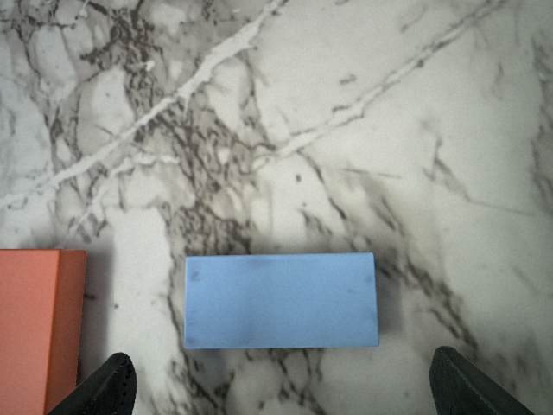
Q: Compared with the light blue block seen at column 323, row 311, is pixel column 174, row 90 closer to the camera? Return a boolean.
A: False
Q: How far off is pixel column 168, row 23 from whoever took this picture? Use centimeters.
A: I'd say 13.8 cm.
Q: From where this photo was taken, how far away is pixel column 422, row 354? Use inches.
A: Roughly 4.6 in.
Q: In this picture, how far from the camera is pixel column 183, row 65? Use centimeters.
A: It's roughly 13.5 cm from the lens.
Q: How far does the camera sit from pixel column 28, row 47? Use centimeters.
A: About 13.9 cm.
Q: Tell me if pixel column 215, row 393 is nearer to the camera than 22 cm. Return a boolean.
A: True
